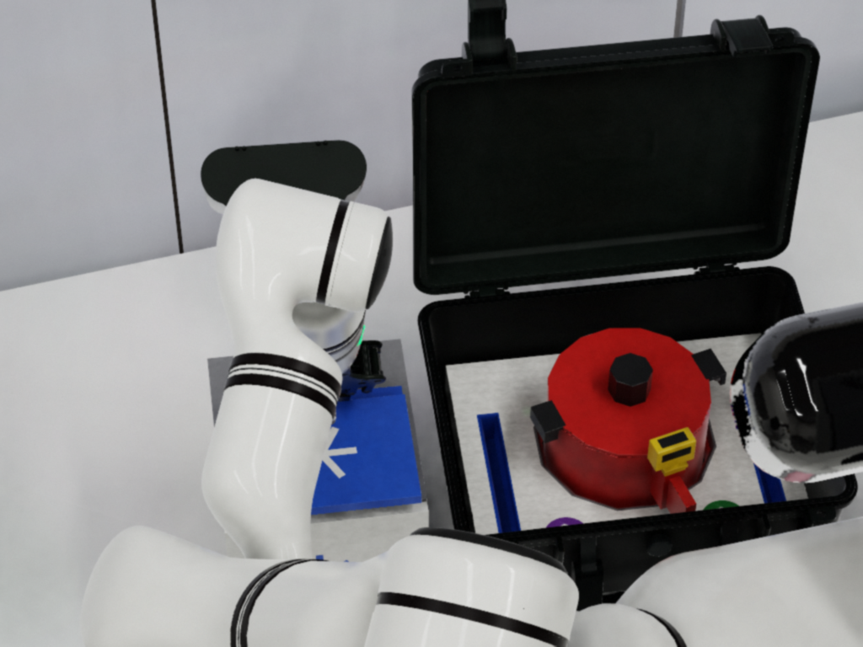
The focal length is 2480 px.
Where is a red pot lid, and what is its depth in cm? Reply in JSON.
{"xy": [645, 391], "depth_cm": 173.3}
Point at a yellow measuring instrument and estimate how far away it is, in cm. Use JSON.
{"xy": [683, 451], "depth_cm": 169.7}
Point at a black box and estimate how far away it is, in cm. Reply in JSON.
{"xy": [600, 155], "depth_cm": 175.7}
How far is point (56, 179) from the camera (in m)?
1.881
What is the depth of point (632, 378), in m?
1.727
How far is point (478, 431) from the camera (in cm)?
179.4
